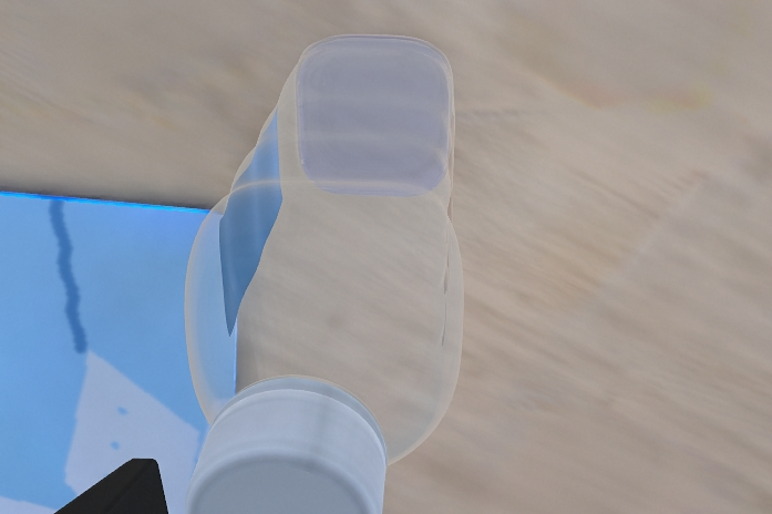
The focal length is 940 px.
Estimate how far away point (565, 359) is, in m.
0.39
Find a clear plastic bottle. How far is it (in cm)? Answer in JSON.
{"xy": [368, 167], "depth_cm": 21.9}
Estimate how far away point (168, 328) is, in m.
0.38
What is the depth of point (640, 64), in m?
0.34
